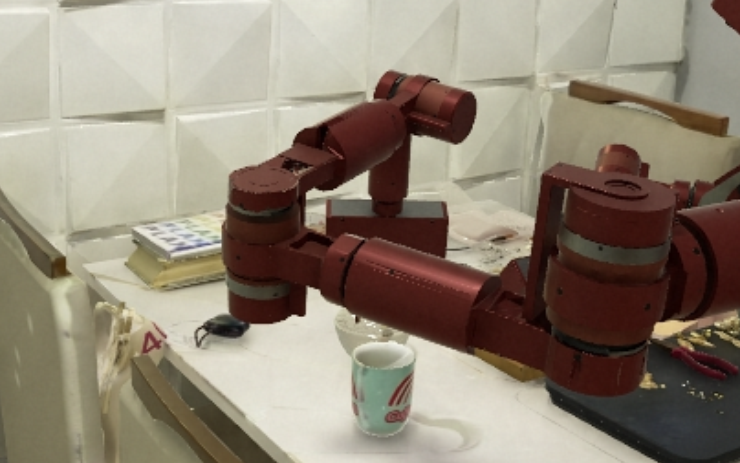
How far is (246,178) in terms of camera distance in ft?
3.838

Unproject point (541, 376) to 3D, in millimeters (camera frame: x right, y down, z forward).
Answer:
(249, 210, 1845)

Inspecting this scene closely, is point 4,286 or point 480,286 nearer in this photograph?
point 480,286

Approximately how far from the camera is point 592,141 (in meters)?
2.552

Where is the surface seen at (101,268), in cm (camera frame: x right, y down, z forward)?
(-46.8, 6.4, 221.9)

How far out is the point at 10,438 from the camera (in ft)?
6.974

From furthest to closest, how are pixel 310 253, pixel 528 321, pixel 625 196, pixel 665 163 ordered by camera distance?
1. pixel 665 163
2. pixel 310 253
3. pixel 528 321
4. pixel 625 196

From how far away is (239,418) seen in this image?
172.5cm

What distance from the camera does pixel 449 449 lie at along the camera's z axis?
1633mm

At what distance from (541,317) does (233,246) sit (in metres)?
0.294

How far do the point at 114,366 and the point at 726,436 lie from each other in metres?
0.889

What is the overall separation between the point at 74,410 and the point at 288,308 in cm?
62.1

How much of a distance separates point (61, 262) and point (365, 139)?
1.986 feet

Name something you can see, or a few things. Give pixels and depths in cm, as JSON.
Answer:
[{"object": "book", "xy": [174, 233], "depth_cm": 218.4}, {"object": "green mug", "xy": [374, 399], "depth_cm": 162.8}, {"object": "chair", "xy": [61, 451], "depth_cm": 178.0}]

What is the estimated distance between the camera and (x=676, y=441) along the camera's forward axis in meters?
1.603

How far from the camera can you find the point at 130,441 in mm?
1398

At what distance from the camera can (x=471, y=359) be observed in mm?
1900

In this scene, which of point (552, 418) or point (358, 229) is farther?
point (552, 418)
